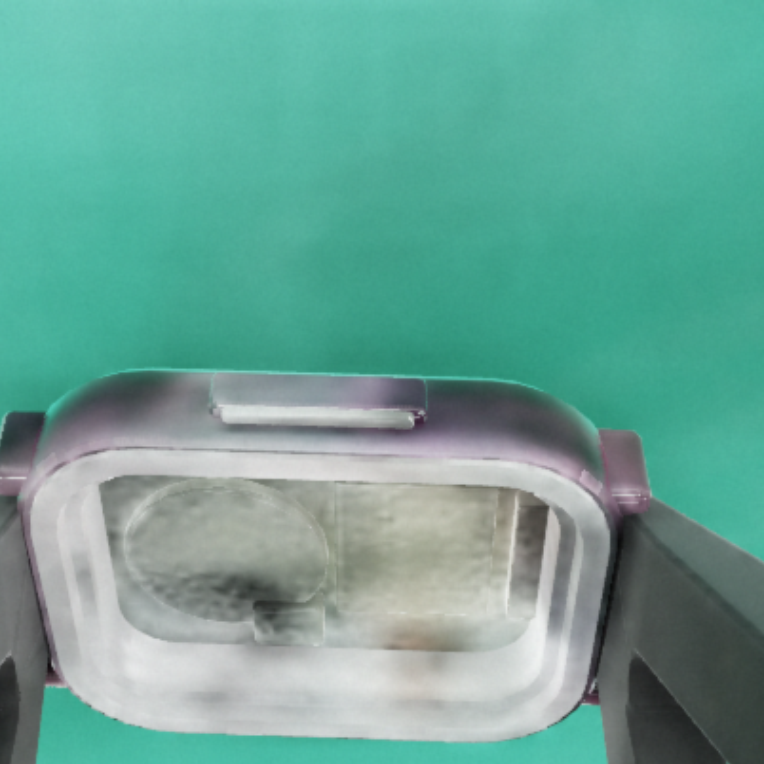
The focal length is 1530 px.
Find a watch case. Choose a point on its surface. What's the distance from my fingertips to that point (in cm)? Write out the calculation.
Where the fingertips would meet: at (321, 551), depth ≈ 12.8 cm
Watch case: at (156, 514), depth ≈ 12.2 cm
Forward = object depth − fingertip depth = 12.2 − 12.8 = -0.6 cm
Right of the fingertips ≈ -1.3 cm
Down from the fingertips ≈ -0.4 cm
Straight-line distance = √(forward² + right² + down²) = √((-0.6)² + (-1.3)² + (-0.4)²) = 1.5 cm
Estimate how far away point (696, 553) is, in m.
0.10
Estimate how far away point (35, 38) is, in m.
0.12
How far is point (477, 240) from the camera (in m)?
0.14
